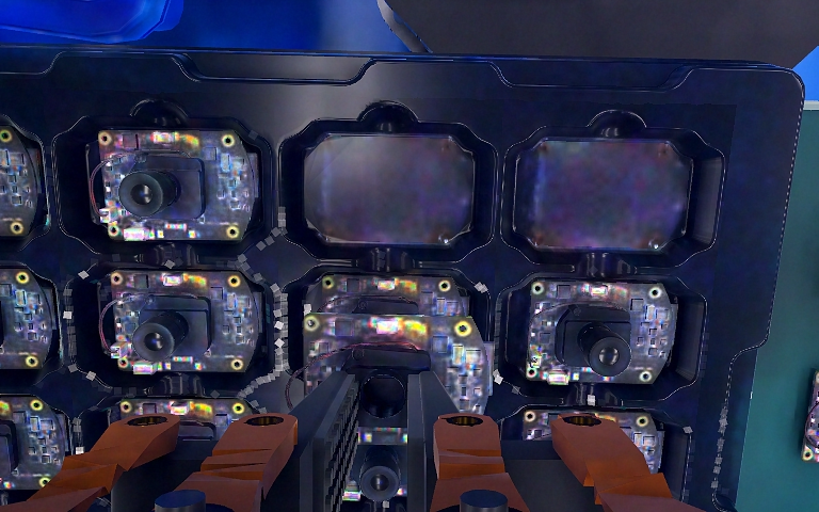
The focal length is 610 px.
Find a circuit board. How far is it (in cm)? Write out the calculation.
Pixel: (557, 350)
Endpoints: (527, 331), (674, 335)
Size in the image = sqrt((674 - 527)^2 + (335 - 331)^2) = 147 px
Physical size: about 5.5 cm
Distance from the camera = focal length * physical size / size in the image = 610 * 5.5 / 147 = 22.8 cm
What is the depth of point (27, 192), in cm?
21.8
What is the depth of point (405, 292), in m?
0.225
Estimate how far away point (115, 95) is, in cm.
20.4
